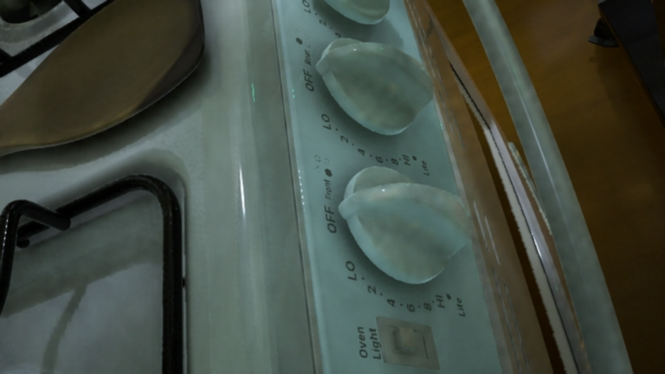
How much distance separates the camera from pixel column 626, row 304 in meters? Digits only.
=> 1.057
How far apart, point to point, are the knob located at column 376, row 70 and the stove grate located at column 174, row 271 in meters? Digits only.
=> 0.122
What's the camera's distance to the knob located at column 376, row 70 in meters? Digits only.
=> 0.301
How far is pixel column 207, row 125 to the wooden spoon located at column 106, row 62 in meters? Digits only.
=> 0.075
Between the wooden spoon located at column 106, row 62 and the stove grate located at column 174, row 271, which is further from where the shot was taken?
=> wooden spoon
